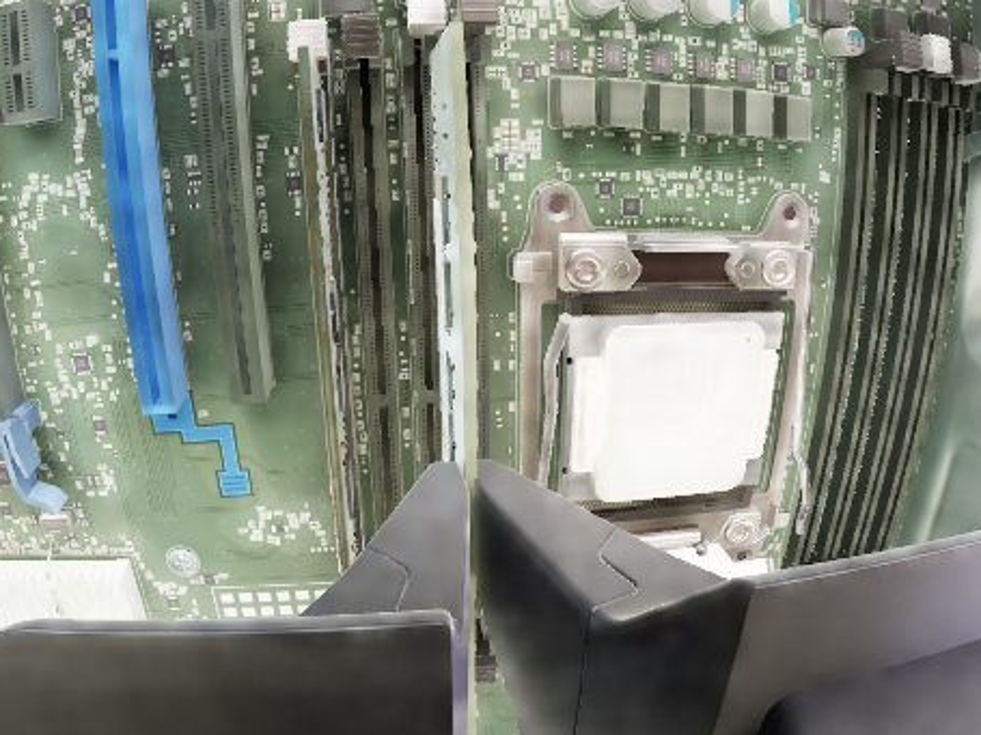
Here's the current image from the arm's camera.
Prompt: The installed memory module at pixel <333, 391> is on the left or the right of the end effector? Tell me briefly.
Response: Looks like left.

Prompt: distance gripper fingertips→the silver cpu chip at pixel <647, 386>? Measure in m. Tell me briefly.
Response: Estimated at 0.061 metres.

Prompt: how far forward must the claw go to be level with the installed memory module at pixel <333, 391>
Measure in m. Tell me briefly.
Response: Roughly 0.018 metres ahead of the tips.

